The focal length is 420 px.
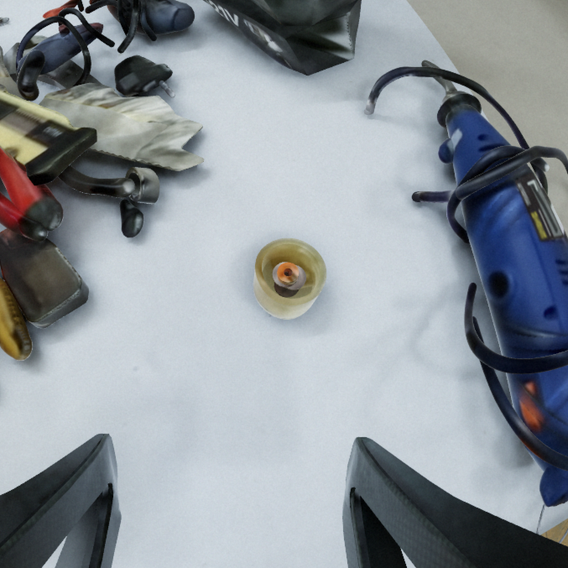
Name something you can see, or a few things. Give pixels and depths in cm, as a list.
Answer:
- translucent yellowish round container (291,252): 18.7 cm

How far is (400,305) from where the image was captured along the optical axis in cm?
19.6

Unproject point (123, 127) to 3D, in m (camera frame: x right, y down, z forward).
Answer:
(-0.083, -0.082, 0.197)

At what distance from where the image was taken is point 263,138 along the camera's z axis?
0.221 meters

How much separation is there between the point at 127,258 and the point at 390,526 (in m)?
0.163

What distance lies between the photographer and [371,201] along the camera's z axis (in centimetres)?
21.4

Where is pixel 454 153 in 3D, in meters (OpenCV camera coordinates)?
(0.095, -0.070, 0.212)

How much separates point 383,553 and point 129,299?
148mm

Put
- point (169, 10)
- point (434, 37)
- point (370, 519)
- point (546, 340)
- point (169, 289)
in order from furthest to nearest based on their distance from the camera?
point (434, 37)
point (169, 10)
point (169, 289)
point (546, 340)
point (370, 519)

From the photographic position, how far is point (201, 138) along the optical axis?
216mm

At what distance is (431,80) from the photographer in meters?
0.259

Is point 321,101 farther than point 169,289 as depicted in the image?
Yes

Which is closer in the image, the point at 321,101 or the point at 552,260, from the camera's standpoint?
the point at 552,260

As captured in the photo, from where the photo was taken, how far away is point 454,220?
7.60 inches

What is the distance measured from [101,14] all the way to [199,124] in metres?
0.155

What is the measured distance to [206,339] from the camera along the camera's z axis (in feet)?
0.587

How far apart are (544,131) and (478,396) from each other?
21.7 cm

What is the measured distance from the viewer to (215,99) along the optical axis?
22.8 cm
